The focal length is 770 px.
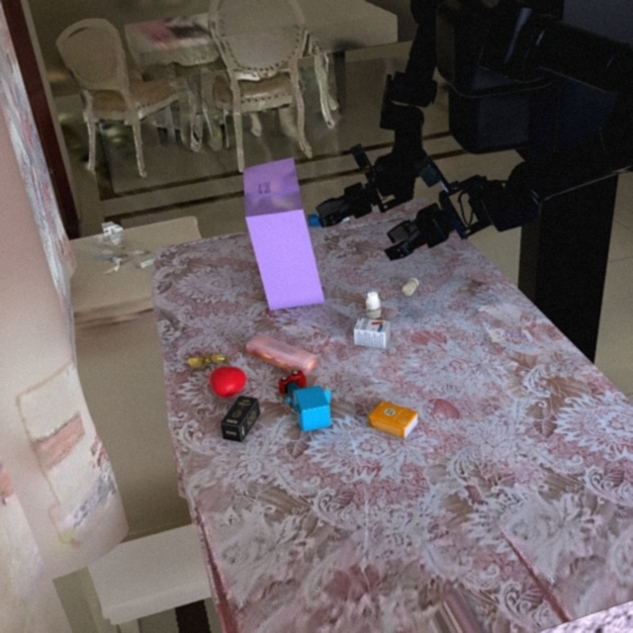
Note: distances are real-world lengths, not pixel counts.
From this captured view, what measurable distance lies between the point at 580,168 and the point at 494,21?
1.061ft

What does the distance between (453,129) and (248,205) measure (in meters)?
0.513

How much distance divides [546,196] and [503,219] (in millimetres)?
86

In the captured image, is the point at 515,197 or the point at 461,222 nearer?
the point at 515,197

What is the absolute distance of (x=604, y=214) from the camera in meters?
1.848

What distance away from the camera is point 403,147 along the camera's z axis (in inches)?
76.81

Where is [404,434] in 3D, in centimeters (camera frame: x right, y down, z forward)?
(15.2, 20.6, 134.9)

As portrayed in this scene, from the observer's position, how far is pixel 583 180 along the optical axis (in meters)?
1.379

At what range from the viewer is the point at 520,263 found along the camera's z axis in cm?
204.3

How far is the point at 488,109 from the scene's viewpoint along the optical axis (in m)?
1.667

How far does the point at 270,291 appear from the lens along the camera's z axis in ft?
5.678

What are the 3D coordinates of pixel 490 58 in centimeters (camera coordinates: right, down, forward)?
(32.4, -48.1, 144.7)

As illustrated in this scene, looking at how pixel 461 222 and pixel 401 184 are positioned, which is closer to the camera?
pixel 461 222

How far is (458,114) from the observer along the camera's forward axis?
1.728m

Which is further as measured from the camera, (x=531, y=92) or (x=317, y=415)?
(x=531, y=92)

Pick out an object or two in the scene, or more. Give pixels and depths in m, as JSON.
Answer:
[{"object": "small white medicine carton", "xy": [377, 329], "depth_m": 1.581}, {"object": "small orange box", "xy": [398, 426], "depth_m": 1.347}, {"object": "blue pencil sharpener", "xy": [310, 416], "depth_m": 1.373}, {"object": "black carton", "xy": [238, 421], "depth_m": 1.368}, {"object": "purple shoe box", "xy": [295, 279], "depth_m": 1.722}]

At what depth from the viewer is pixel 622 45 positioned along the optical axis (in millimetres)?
1307

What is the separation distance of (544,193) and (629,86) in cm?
23.5
